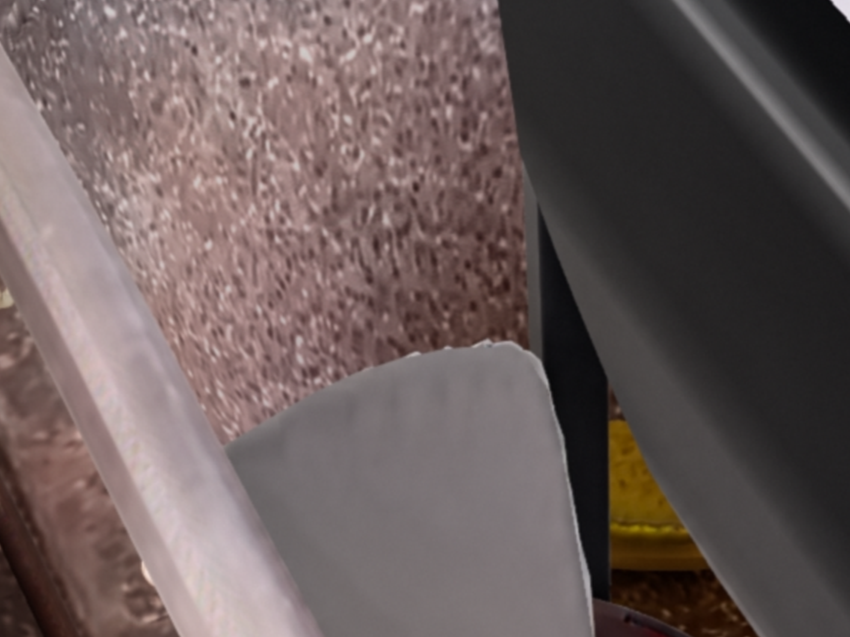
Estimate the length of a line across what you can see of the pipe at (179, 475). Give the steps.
Physical size ~ 2.4 cm
Endpoints: (118, 510), (224, 451)
Size in pixels = sqrt((224 - 118)**2 + (510 - 451)**2) = 121 px
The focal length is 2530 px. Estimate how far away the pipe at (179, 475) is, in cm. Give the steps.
Depth = focal length * physical size / size in pixels = 2530 * 2.4 / 121 = 50.2 cm
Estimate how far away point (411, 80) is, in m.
1.07
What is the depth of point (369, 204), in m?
1.07
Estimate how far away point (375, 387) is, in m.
0.56
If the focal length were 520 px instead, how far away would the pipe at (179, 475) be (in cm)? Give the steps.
Depth = focal length * physical size / size in pixels = 520 * 2.4 / 121 = 10.3 cm
